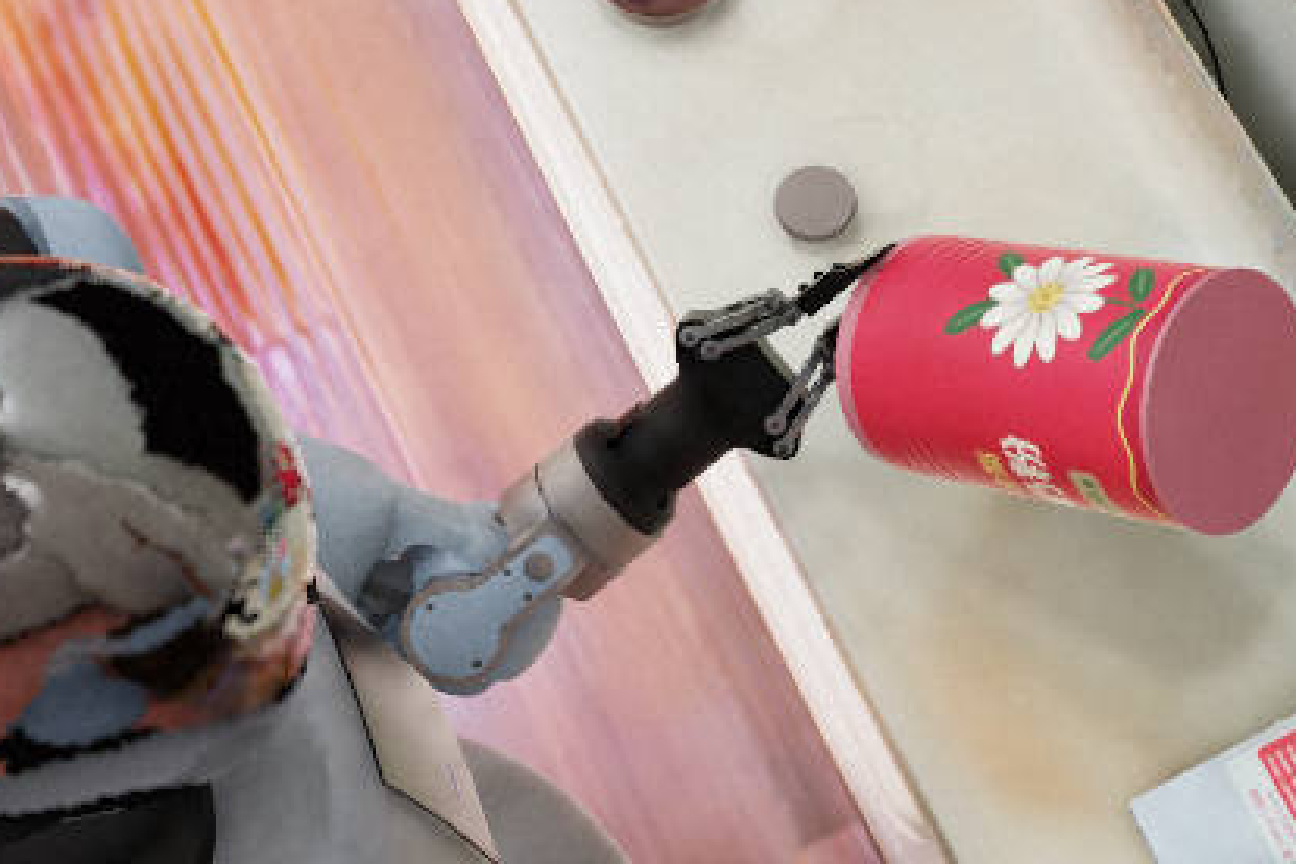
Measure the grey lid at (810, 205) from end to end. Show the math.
True span ≈ 4.8 cm
Edges: (774, 205), (856, 205)
Span in the image = 856 − 774 = 82 px
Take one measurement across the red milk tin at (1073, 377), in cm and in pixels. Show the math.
True span ≈ 12.6 cm
Edges: (1059, 503), (1088, 250)
Span in the image = √((1088 − 1059)² + (503 − 250)²) = 255 px
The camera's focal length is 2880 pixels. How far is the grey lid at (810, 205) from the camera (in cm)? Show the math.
Depth = focal length × true span / span in the image = 2880 × 4.8 / 82 = 168.6 cm
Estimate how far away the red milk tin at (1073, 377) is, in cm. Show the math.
Depth = focal length × true span / span in the image = 2880 × 12.6 / 255 = 142.3 cm
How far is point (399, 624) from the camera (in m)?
1.537
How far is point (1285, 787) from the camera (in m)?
1.483
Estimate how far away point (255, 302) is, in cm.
216.5
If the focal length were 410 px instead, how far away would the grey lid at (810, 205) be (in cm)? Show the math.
Depth = focal length × true span / span in the image = 410 × 4.8 / 82 = 24.0 cm
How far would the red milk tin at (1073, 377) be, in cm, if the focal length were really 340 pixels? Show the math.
Depth = focal length × true span / span in the image = 340 × 12.6 / 255 = 16.8 cm
